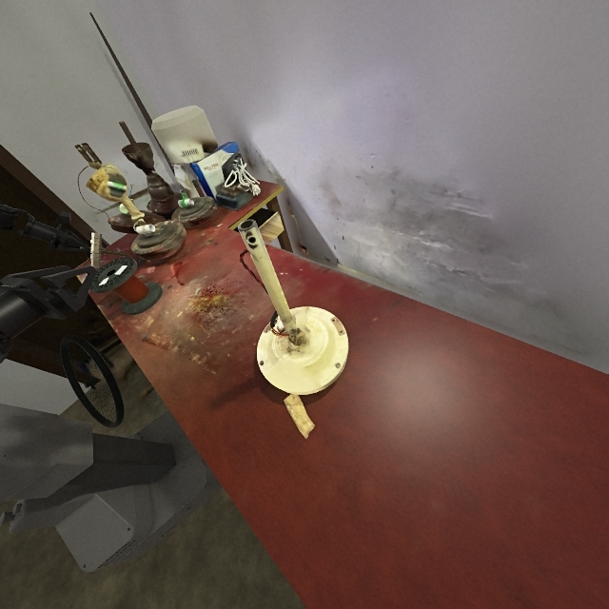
depth to the wire spool at pixel (131, 290): 71.9 cm
the spot at pixel (150, 545) depth: 106.7 cm
camera-to-cream fan motor at pixel (320, 362) distance: 45.5 cm
measured distance the grey round metal rotor at pixel (94, 260) to the wire spool at pixel (131, 290): 30.9 cm
